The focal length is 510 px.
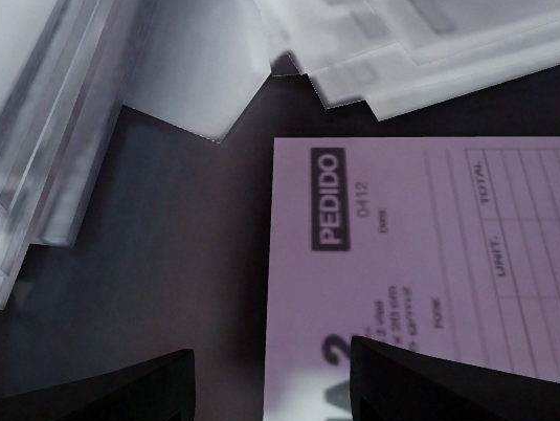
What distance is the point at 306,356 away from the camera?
0.13 meters

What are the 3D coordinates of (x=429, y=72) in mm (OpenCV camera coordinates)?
(52, -48, 175)

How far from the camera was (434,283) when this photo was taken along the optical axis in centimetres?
13.8

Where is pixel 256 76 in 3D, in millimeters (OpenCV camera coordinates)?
(-8, -49, 184)

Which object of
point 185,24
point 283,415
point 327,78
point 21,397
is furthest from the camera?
point 185,24

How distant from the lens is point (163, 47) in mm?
192

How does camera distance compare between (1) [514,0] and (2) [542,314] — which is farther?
(1) [514,0]

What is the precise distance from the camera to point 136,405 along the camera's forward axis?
74 millimetres

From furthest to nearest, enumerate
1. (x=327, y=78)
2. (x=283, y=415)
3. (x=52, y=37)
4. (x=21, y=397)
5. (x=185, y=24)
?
(x=185, y=24) > (x=327, y=78) > (x=52, y=37) > (x=283, y=415) > (x=21, y=397)

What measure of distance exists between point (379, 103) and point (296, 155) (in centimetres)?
3.5

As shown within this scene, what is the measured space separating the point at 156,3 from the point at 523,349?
17.8 centimetres

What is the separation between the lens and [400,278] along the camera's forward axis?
139 mm

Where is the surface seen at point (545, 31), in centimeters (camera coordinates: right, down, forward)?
(9.9, -6.7, 18.6)

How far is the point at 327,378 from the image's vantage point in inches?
5.01

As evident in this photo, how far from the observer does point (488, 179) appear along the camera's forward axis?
15.4 centimetres

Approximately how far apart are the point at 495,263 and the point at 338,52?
8.8 cm

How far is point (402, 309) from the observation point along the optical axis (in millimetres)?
135

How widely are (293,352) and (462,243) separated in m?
0.06

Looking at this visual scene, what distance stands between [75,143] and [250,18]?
0.08 meters

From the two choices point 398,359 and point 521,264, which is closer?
point 398,359

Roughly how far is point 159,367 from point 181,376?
0.01 meters

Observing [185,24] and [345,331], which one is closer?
[345,331]

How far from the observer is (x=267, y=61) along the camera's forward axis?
187 mm
